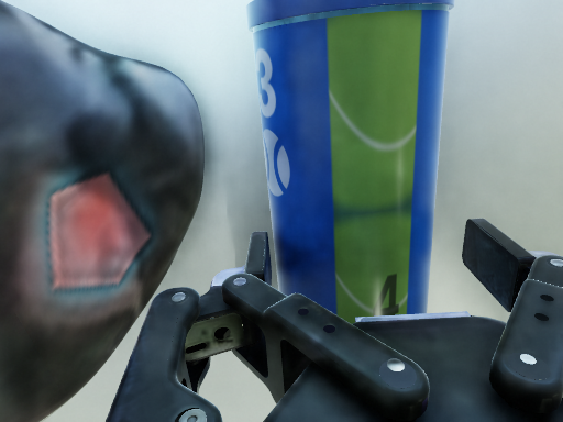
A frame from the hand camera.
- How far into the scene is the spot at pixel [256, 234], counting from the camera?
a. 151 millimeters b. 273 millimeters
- a
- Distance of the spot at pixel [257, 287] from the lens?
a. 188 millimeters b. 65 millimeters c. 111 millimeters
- c
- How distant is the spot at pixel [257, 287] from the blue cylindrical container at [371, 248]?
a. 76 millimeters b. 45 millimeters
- b
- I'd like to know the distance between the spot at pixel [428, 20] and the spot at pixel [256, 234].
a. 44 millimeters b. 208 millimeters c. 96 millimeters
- c
